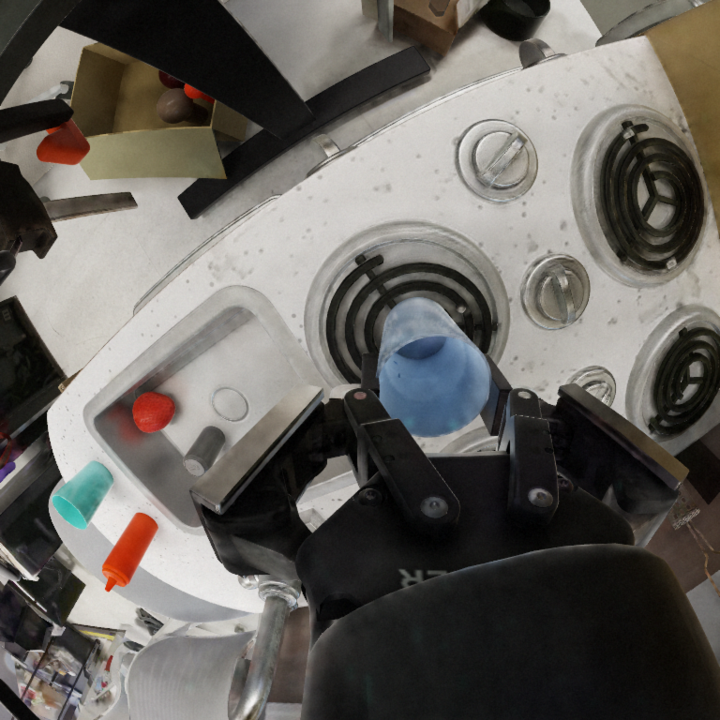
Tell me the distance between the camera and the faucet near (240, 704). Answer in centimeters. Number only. 16.8
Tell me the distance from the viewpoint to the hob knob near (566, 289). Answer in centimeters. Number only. 19.7
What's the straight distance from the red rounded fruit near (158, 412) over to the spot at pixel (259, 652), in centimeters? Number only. 24.0
